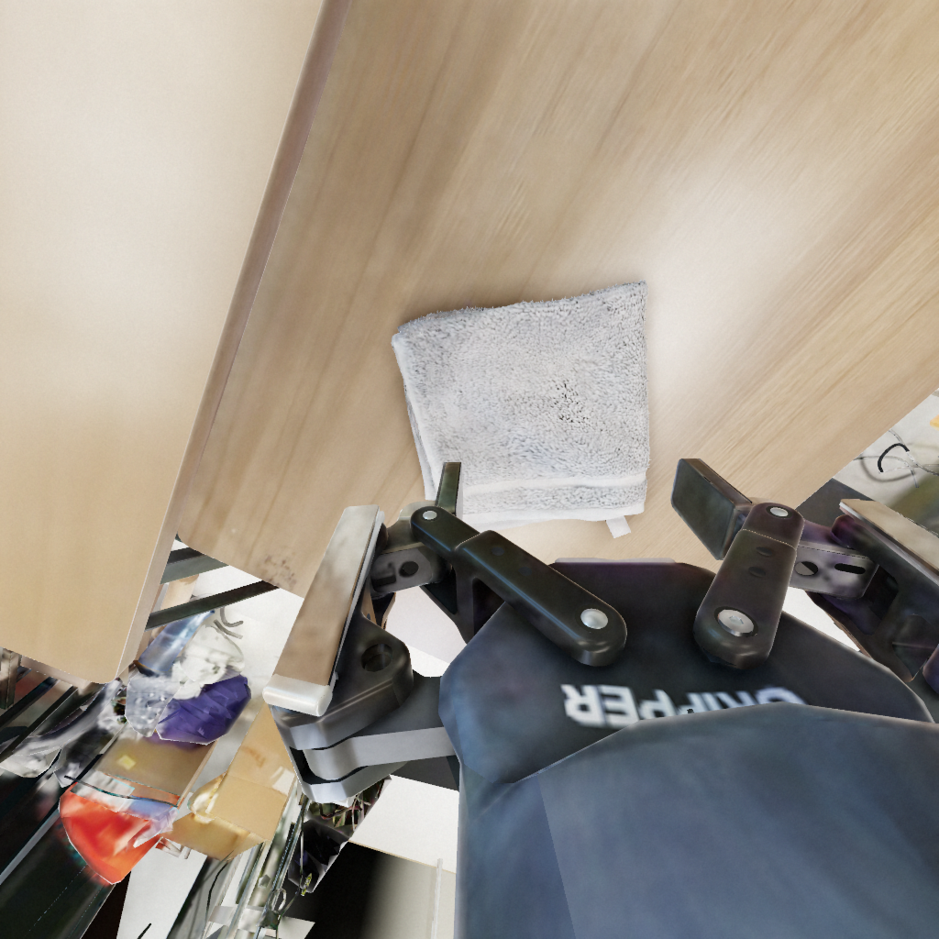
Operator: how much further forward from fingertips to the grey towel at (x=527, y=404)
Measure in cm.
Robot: approximately 10.9 centimetres
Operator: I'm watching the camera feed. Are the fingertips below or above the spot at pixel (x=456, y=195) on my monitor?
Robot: below
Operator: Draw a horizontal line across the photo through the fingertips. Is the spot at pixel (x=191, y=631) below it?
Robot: yes
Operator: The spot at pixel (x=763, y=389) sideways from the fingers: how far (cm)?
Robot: right 17.0 centimetres
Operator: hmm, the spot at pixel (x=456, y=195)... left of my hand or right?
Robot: left
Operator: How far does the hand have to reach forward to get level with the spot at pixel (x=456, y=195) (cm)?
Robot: approximately 13.5 centimetres
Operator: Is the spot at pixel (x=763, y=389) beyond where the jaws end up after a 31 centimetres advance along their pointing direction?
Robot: no
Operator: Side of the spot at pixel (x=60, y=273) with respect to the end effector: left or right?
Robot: left
